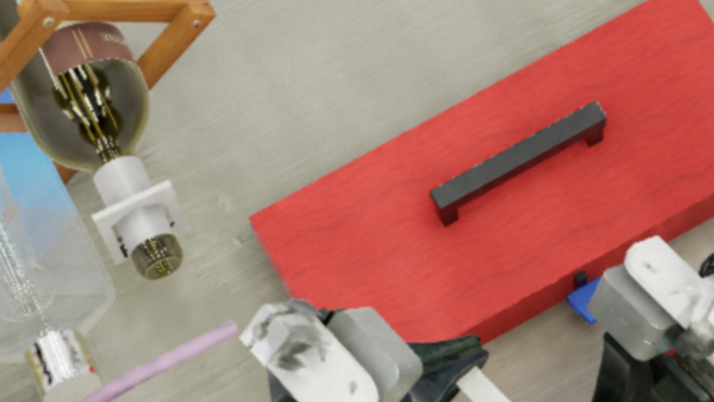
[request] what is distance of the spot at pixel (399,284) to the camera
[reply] approximately 4.9 ft
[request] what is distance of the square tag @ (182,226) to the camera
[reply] approximately 4.7 ft
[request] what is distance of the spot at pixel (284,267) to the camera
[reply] approximately 4.9 ft
